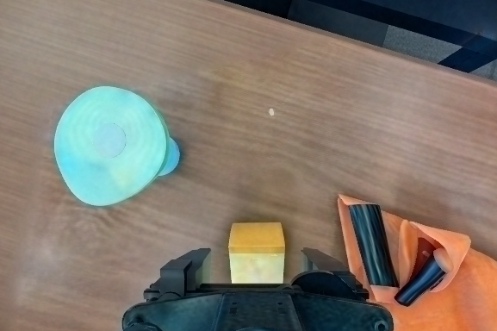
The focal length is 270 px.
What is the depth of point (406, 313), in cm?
19.3
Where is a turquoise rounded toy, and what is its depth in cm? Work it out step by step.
Position in the image: (114, 137)
Edges: (59, 168), (162, 117)
Span in the image = sqrt((162 - 59)**2 + (168 - 117)**2) = 115 px
True span ~ 6.1 cm
Depth = focal length * true span / span in the image = 270 * 6.1 / 115 = 14.3 cm
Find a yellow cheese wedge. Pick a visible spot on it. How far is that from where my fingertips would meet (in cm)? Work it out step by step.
Where the fingertips would meet: at (256, 270), depth ~ 16.7 cm
Yellow cheese wedge: at (262, 240), depth ~ 18.2 cm
Forward = object depth - fingertip depth = 18.2 - 16.7 = 1.5 cm
Right of the fingertips ~ 0.4 cm
Down from the fingertips ~ -1.3 cm
Total distance = sqrt(forward**2 + right**2 + down**2) = sqrt(1.5**2 + 0.4**2 + (-1.3)**2) = 2.0 cm
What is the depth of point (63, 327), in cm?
20.8
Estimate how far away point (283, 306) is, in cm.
9.2
